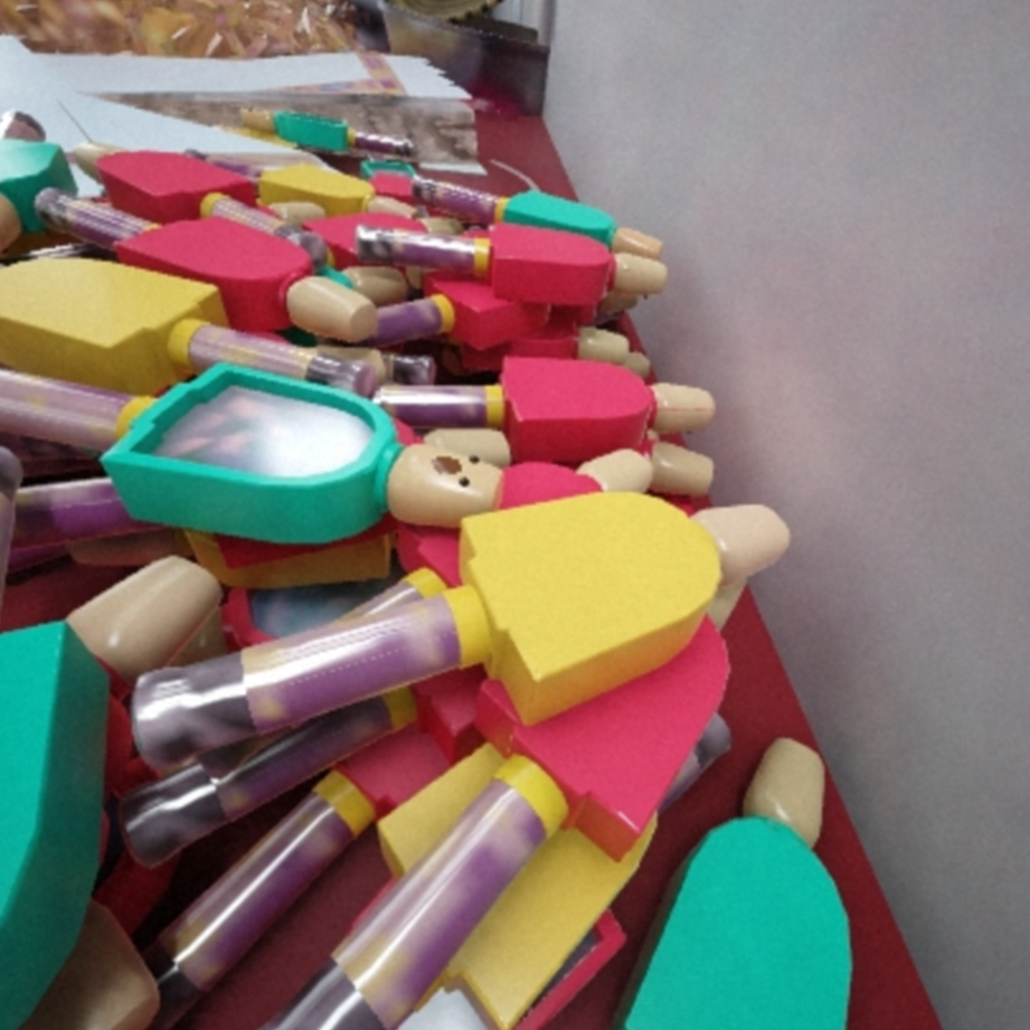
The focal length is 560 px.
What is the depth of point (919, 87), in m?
0.198
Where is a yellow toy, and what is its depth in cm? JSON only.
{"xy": [564, 594], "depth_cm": 15.4}
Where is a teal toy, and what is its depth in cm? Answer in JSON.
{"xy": [704, 1013], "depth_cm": 15.5}
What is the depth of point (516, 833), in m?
0.136
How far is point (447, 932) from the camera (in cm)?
12.1
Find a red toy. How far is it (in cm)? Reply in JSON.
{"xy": [275, 285], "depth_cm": 25.7}
